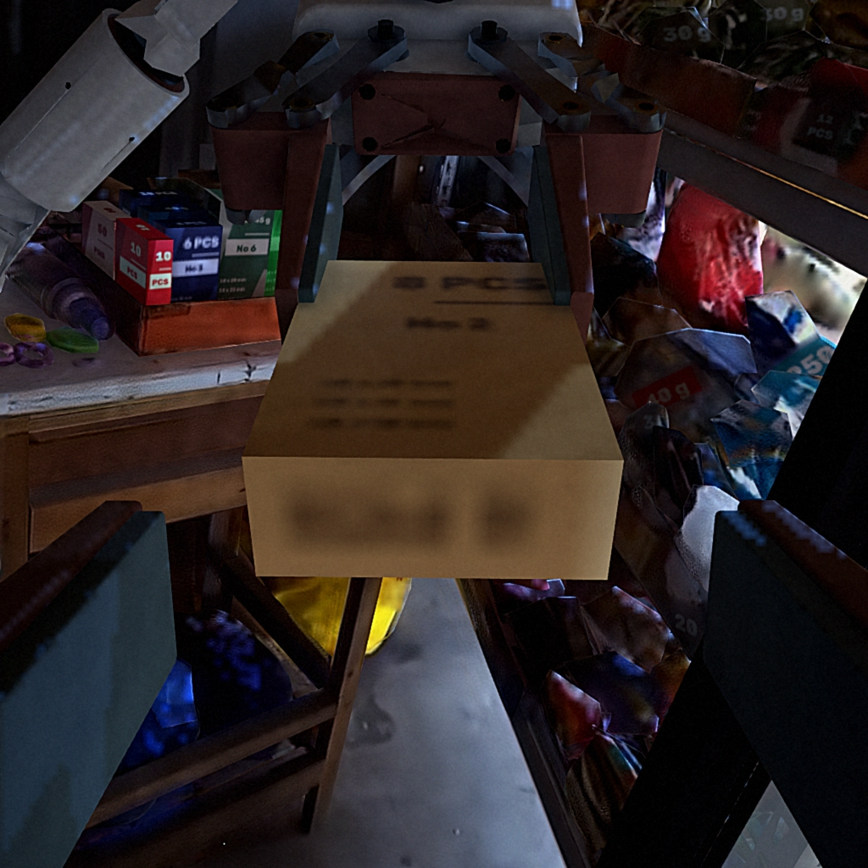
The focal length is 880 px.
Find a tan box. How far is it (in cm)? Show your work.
Position in the image: (496, 413)
Endpoints: (256, 417), (610, 421)
Apparent size = √((610 - 256)² + (421 - 417)²) = 354 px
True size ≈ 5.4 cm
Distance = focal length × true size / apparent size = 880 × 5.4 / 354 = 13.4 cm
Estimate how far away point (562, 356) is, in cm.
15.3
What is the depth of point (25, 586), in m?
0.079
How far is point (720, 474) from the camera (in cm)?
83.7
